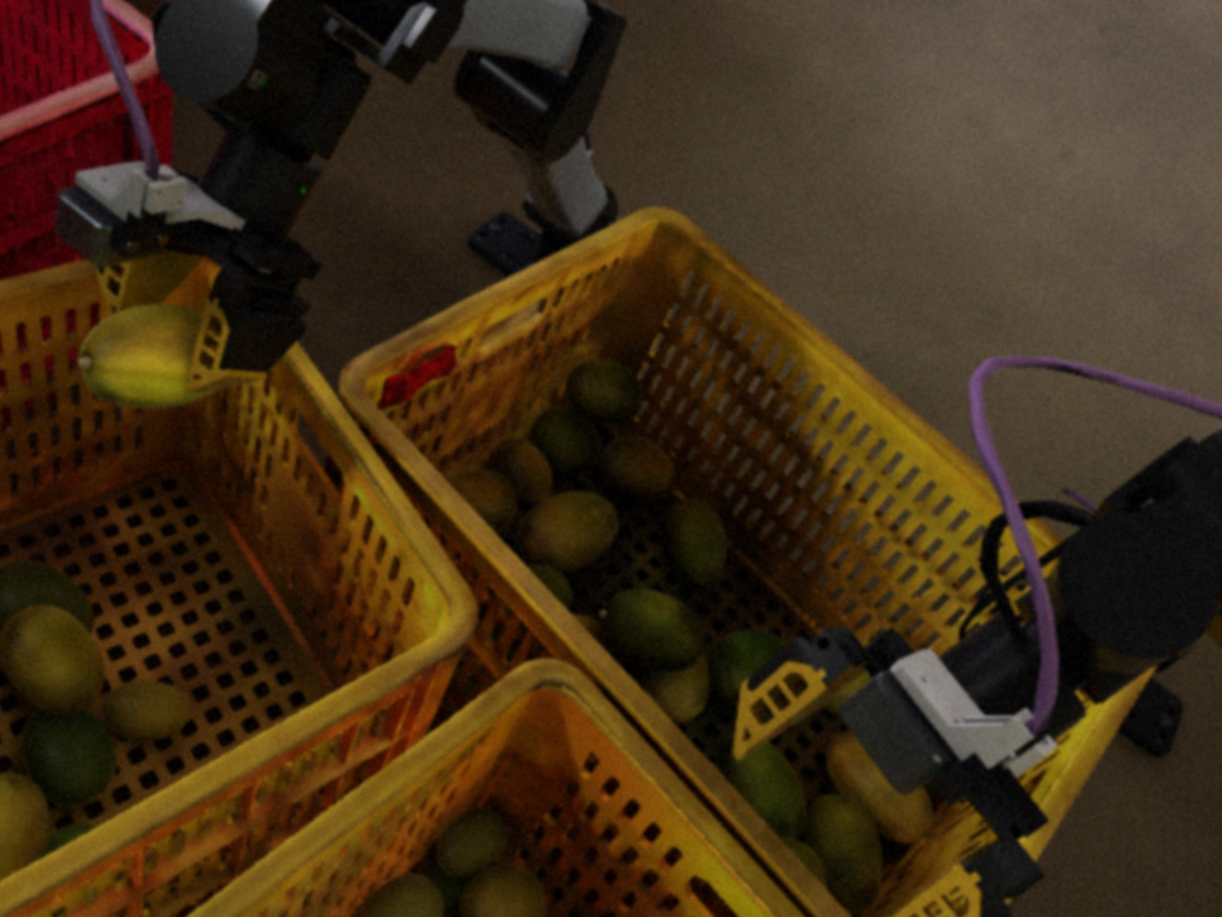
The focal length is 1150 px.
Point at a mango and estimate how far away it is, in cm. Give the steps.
Position in the image: (145, 357)
Edge pixels: (135, 306), (152, 410)
Span in pixels = √((152 − 135)² + (410 − 306)²) = 105 px
Physical span ≈ 5.9 cm
Depth = focal length × physical span / span in pixels = 1150 × 5.9 / 105 = 64.6 cm
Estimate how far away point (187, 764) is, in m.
0.792
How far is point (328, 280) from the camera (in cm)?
113.9
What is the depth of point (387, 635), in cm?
74.3
